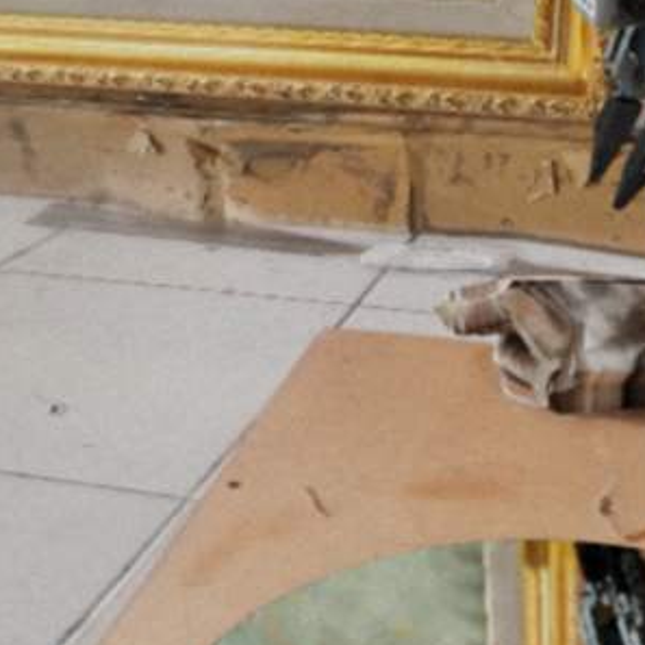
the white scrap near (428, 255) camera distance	1036 millimetres
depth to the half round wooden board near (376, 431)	741 millimetres
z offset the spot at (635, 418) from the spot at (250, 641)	201 millimetres
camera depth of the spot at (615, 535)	628 millimetres
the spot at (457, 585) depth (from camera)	585 millimetres
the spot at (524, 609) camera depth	567 millimetres
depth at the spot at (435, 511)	654 millimetres
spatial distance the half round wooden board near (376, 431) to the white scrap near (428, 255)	322 millimetres
